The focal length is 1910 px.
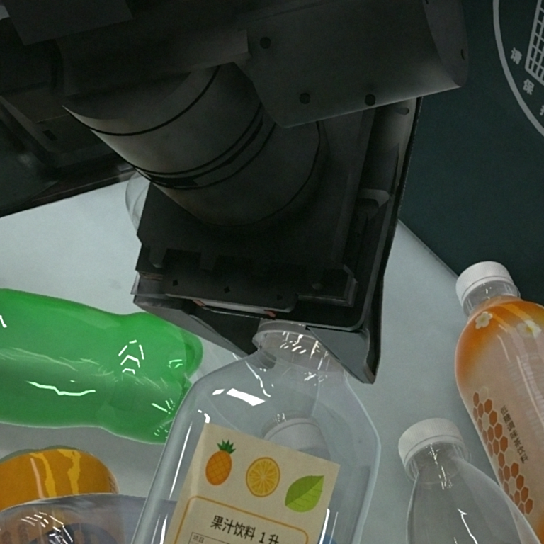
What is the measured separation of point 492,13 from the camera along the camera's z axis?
1.00 meters

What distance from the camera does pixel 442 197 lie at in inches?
42.70

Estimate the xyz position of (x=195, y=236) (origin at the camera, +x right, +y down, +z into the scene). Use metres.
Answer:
(-0.026, -0.012, 0.659)

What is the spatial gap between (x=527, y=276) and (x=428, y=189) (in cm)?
8.4

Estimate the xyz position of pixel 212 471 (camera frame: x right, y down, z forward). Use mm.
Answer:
(-21, 69, 664)

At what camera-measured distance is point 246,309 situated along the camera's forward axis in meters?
0.66

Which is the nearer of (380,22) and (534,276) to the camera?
(380,22)

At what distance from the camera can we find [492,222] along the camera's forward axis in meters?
1.06

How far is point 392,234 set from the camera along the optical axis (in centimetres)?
69.7

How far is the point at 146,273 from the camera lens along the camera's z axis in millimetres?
672

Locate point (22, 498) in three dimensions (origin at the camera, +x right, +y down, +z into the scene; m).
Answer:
(-0.106, 0.096, 0.809)

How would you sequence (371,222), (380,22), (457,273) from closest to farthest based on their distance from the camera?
1. (380,22)
2. (371,222)
3. (457,273)

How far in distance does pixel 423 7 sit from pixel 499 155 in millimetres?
507

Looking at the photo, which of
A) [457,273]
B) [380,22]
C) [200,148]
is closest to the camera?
[380,22]

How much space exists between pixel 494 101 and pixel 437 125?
0.05m

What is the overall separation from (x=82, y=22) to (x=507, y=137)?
520mm

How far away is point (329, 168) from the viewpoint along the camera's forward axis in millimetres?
649

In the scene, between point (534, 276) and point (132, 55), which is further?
point (534, 276)

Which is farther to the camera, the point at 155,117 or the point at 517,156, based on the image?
the point at 517,156

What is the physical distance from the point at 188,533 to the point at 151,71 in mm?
178

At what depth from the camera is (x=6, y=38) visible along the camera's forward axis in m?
0.58

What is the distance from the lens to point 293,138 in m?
0.62

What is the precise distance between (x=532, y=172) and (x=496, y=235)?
53 mm
